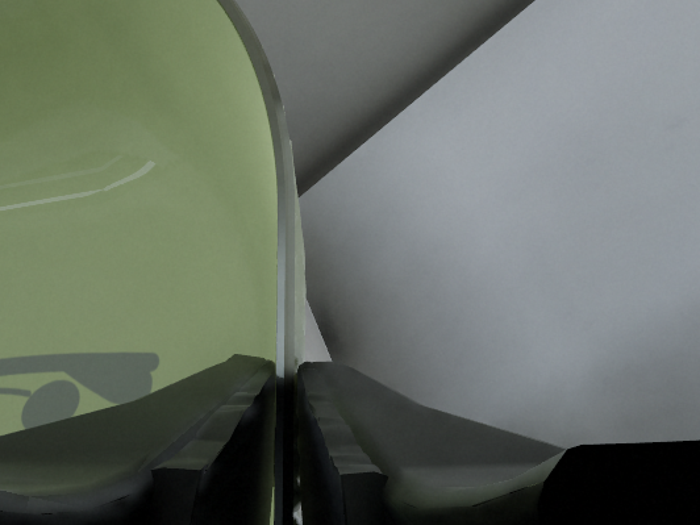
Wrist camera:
What depth would a depth sensor at the camera report for the spot at pixel [79, 379]? (Unit: millimeters) 148 millimeters
What depth would a depth sensor at the camera report for the spot at pixel [69, 130]? (Unit: millimeters) 152 millimeters
What depth would a depth sensor at the camera report for the spot at pixel [179, 95]? (Unit: millimeters) 135 millimeters
What depth would a depth sensor at the camera report for the spot at pixel [220, 288]? (Unit: millimeters) 138 millimeters
